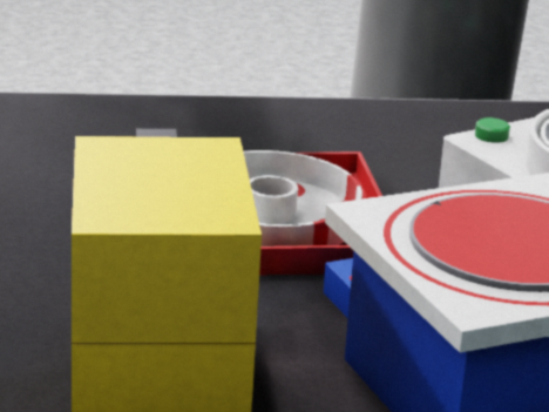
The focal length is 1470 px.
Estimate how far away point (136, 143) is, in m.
0.846
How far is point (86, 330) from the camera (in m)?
0.761
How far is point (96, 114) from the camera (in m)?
1.217
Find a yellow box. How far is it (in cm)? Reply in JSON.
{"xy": [178, 339], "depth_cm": 76.6}
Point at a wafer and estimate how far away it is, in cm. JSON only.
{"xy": [461, 234], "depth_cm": 80.0}
